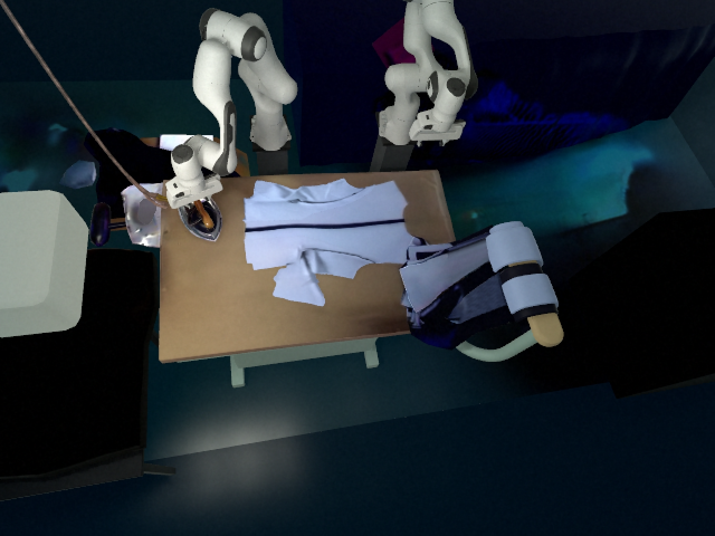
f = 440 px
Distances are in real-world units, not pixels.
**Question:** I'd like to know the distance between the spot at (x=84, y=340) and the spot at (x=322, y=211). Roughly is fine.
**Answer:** 3 ft

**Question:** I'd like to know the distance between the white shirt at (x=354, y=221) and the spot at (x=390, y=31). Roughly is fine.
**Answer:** 4 ft

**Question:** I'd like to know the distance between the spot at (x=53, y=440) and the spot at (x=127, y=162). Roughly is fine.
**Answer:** 4 ft

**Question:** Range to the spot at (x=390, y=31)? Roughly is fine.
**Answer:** 8 ft

